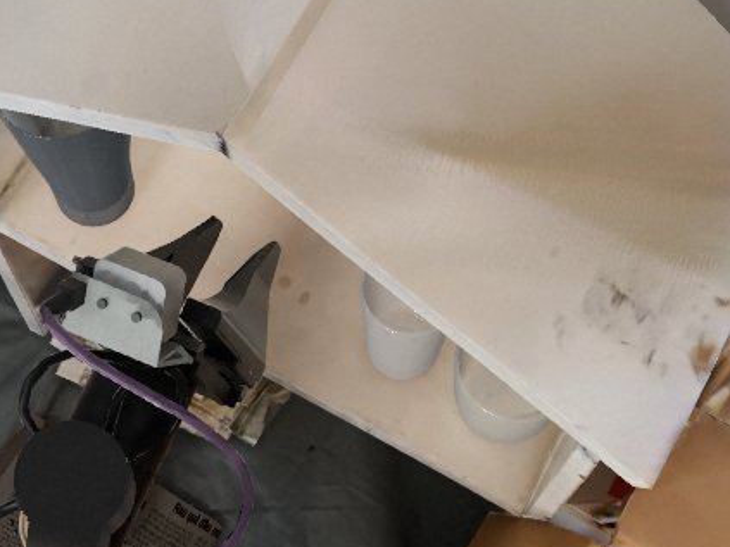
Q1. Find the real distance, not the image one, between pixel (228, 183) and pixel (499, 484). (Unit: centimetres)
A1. roughly 26.6 centimetres

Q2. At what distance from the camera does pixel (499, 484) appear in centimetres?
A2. roughly 104.3 centimetres

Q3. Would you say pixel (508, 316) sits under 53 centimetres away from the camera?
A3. no

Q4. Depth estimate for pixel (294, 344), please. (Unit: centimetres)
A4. roughly 107.1 centimetres

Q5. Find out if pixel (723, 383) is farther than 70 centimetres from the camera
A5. yes

